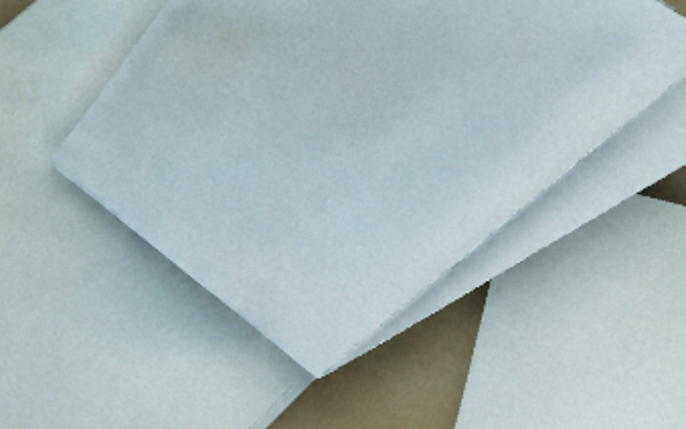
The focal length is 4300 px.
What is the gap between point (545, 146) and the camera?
37.14 inches

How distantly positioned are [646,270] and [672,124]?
0.117ft

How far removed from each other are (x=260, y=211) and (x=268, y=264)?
0.013 meters

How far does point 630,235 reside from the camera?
978mm

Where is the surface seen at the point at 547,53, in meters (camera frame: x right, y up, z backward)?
(0.045, 0.036, -0.949)

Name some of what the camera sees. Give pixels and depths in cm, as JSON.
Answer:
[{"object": "small white paper", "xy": [365, 51], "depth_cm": 96.9}]

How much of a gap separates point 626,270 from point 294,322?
0.079 meters

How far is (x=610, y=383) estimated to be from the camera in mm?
964

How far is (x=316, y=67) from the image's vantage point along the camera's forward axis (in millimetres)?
971

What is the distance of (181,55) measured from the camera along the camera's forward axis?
98.2 cm

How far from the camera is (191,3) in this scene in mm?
986

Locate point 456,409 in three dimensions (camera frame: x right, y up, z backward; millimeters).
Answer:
(26, -44, -968)

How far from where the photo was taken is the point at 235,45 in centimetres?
97.9

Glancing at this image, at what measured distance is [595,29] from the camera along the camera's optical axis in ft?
3.109

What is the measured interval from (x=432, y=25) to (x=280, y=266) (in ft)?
0.210
